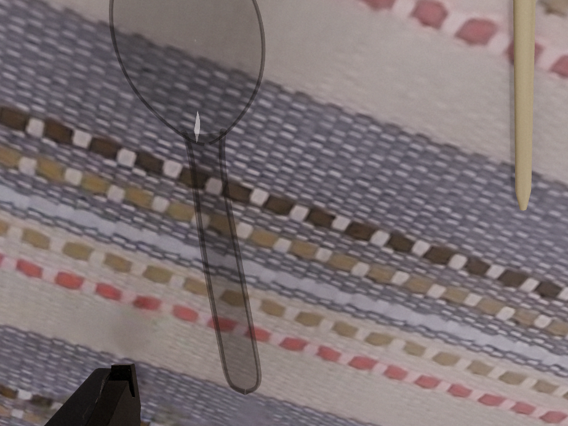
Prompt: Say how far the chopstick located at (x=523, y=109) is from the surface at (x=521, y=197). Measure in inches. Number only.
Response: 1.2

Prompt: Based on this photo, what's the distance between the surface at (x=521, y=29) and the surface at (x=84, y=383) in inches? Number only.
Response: 5.4

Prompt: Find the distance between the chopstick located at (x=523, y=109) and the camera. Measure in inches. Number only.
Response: 7.7

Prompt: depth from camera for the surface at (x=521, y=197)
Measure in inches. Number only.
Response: 8.5

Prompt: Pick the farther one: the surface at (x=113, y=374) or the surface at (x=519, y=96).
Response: surface at (x=519, y=96)

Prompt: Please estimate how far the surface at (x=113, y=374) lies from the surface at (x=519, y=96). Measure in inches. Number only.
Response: 5.4

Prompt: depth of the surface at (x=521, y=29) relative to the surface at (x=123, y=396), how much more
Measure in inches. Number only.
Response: 3.5

